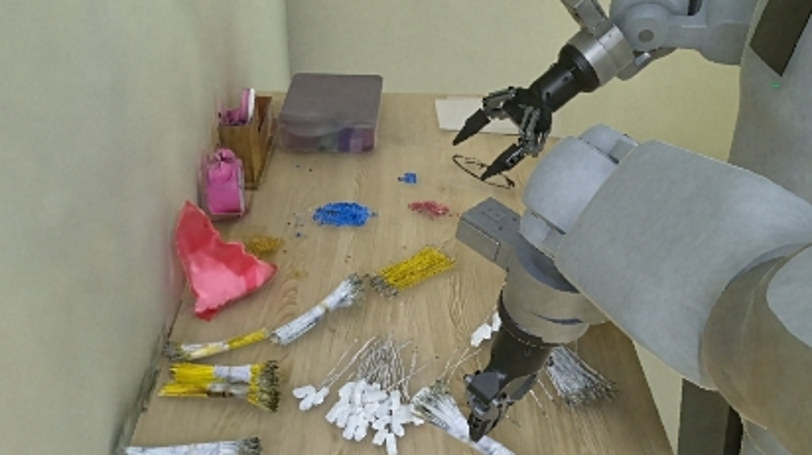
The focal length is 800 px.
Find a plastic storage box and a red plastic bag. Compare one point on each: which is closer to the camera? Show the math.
Plastic storage box: pixel (320, 136), depth ≈ 144.3 cm
Red plastic bag: pixel (219, 280), depth ≈ 108.2 cm
Depths: 108.2 < 144.3
Closer to the camera: red plastic bag
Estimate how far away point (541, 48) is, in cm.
232.2
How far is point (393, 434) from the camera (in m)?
0.894
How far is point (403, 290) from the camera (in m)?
1.119
